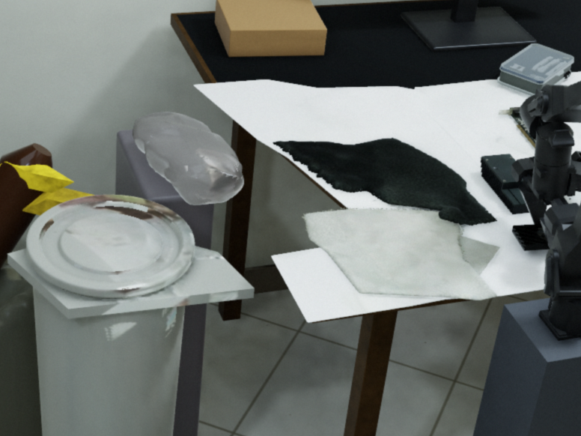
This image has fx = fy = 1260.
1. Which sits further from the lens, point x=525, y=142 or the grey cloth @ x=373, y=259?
point x=525, y=142
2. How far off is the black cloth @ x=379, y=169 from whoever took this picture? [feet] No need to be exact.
7 feet
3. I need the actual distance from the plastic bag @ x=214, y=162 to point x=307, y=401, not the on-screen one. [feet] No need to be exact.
3 feet
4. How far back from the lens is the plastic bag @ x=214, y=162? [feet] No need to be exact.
7 feet
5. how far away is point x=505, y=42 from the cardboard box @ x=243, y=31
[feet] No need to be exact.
2 feet
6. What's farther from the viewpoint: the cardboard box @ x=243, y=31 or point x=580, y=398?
the cardboard box @ x=243, y=31
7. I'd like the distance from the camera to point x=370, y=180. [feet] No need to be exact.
7 feet
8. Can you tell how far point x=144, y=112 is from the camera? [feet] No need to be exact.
9 feet
